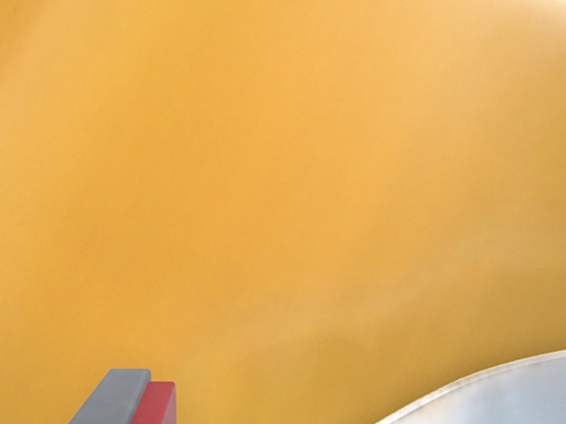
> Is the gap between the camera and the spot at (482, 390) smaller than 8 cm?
no
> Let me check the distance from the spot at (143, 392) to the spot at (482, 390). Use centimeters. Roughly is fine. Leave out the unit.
6
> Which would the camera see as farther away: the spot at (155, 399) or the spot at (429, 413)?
spot at (429, 413)
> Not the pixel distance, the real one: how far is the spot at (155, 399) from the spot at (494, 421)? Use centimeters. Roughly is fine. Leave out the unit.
6
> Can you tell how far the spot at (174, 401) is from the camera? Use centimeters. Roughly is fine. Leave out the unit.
10
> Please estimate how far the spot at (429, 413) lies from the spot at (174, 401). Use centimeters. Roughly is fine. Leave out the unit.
5
